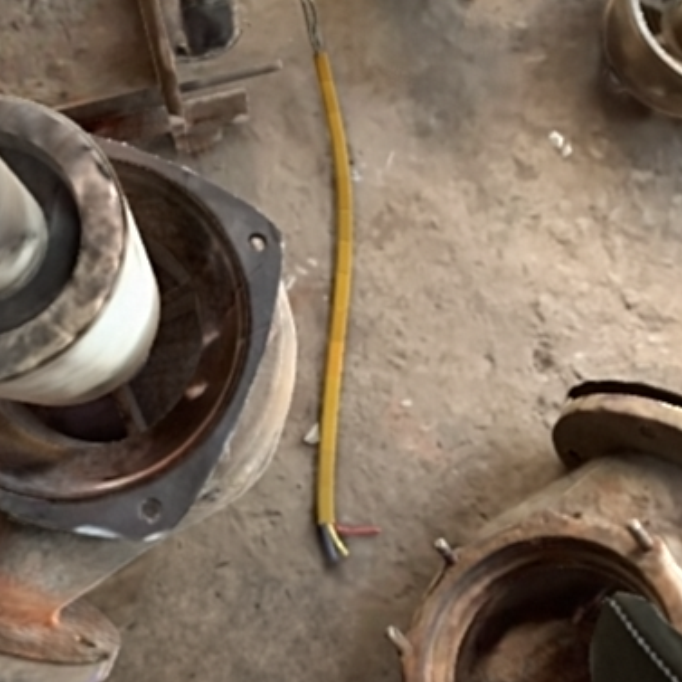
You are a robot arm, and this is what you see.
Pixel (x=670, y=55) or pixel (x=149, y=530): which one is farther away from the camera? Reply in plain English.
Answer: The more distant is pixel (x=670, y=55).
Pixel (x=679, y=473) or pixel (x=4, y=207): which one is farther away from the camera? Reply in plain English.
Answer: The more distant is pixel (x=679, y=473).
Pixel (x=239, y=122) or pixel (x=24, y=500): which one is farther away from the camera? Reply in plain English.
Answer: The more distant is pixel (x=239, y=122).
